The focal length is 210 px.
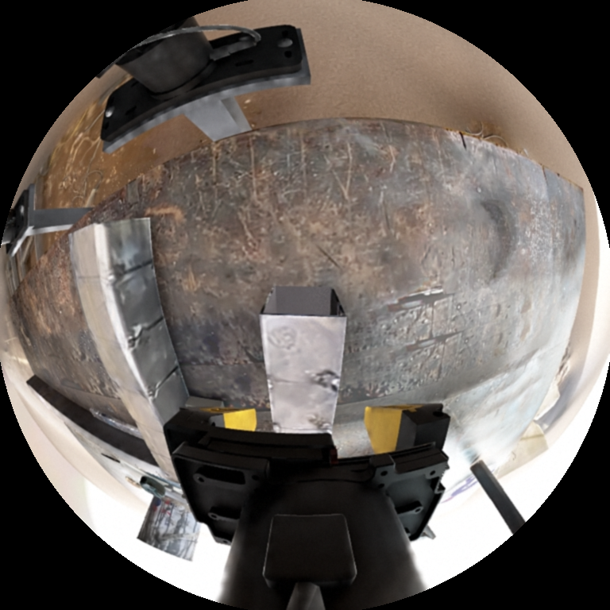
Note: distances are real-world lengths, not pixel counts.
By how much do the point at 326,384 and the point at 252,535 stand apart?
4.01 inches

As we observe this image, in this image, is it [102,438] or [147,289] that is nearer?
[147,289]

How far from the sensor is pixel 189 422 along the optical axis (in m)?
0.070

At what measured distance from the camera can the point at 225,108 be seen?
0.468ft

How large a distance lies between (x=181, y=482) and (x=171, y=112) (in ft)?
0.804

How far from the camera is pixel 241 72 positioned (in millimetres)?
86

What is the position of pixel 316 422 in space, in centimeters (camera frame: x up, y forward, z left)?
(-8.6, 14.1, -0.8)

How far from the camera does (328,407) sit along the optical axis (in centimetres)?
13.5

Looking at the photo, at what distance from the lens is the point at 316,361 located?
0.121 m

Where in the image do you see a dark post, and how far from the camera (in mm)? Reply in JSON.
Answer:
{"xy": [476, 469], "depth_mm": 286}

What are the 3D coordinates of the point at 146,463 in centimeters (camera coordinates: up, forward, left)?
(-23.5, 19.2, 23.5)

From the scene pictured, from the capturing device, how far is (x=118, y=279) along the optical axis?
10.7 centimetres

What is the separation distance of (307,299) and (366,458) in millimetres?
123

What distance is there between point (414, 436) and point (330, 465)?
0.149 ft

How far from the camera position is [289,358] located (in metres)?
0.121

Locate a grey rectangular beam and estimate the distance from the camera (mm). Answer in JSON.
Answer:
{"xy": [113, 442], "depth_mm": 196}

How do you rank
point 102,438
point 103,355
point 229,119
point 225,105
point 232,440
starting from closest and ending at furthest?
point 232,440 → point 103,355 → point 225,105 → point 229,119 → point 102,438

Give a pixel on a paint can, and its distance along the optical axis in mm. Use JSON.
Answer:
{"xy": [172, 507], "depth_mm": 329}

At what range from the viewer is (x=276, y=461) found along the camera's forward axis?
5.6cm

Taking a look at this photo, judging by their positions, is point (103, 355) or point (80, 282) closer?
point (80, 282)
